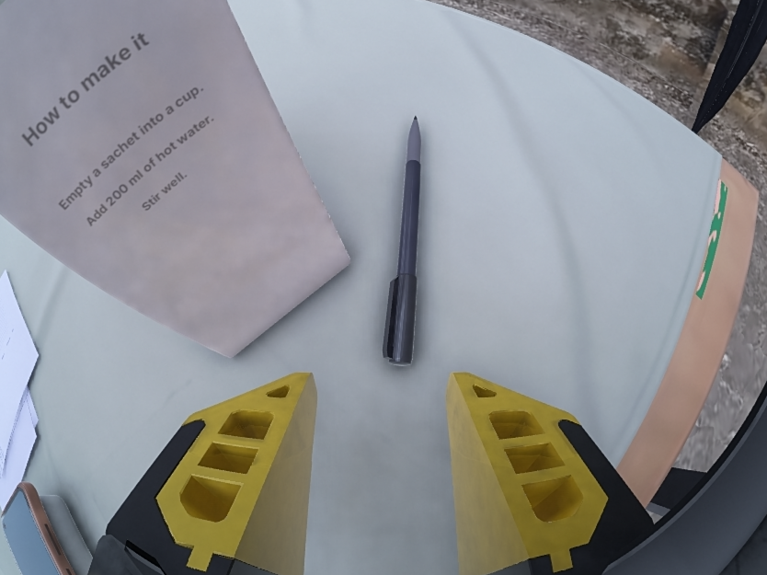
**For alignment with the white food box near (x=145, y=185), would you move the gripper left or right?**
left

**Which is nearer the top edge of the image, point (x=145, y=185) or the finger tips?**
Point (x=145, y=185).

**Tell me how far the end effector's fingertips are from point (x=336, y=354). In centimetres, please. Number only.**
6.0

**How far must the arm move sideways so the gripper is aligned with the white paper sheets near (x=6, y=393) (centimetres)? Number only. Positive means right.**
-33.7

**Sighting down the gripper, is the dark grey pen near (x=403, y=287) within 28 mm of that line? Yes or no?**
Yes.

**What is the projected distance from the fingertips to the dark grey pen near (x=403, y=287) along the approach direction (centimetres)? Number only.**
5.8

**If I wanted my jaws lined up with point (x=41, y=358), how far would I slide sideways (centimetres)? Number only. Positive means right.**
-27.2

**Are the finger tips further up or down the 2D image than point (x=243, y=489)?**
Up.

